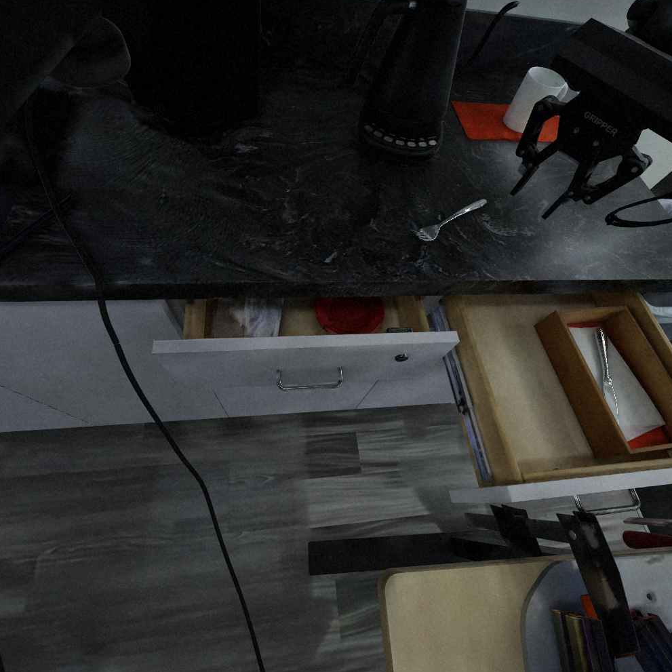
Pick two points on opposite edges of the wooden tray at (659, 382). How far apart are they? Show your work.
Physical span ≈ 17.3 cm
Edges: (570, 405), (661, 362)
Span in the image = √((661 - 570)² + (405 - 362)²) = 101 px
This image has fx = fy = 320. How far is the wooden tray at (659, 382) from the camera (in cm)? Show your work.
Depth = focal length × physical span / span in the image = 320 × 17.3 / 101 = 54.8 cm
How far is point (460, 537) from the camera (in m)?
1.016
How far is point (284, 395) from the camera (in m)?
0.945
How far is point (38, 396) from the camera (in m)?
0.767
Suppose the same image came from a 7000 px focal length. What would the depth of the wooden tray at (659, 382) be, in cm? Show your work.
Depth = focal length × physical span / span in the image = 7000 × 17.3 / 101 = 1199.0 cm
